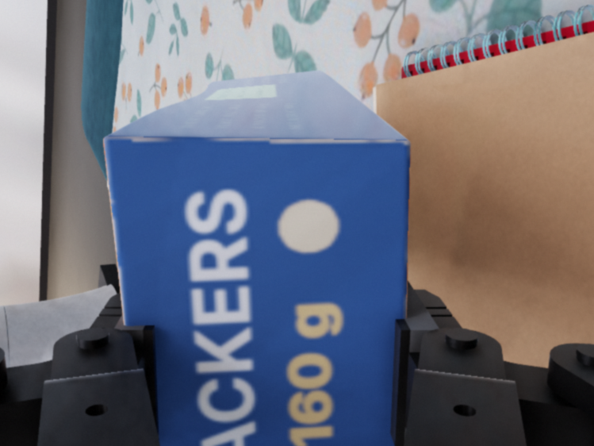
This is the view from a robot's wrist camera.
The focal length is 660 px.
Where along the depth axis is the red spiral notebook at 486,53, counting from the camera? 281 millimeters
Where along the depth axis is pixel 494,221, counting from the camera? 269 millimeters
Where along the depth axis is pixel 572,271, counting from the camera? 238 millimeters
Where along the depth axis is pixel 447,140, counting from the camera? 291 millimeters
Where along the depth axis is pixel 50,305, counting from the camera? 845 millimeters
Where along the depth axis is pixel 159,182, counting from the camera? 106 millimeters
